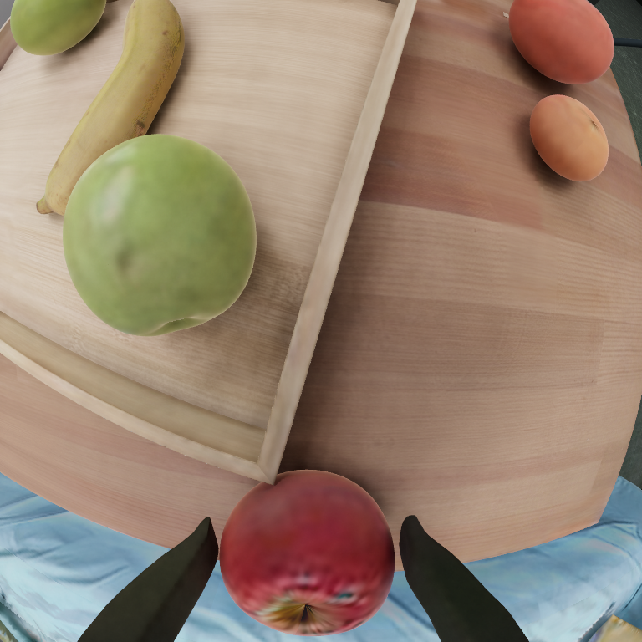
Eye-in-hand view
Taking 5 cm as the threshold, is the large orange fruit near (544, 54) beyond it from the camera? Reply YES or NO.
YES
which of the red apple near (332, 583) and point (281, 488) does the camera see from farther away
point (281, 488)
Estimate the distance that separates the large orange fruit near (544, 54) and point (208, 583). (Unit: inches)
roughly 23.7 in
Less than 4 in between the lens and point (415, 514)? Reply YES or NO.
NO
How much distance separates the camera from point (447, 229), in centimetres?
roughly 14.1 cm
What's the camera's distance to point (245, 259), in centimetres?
roughly 9.4 cm
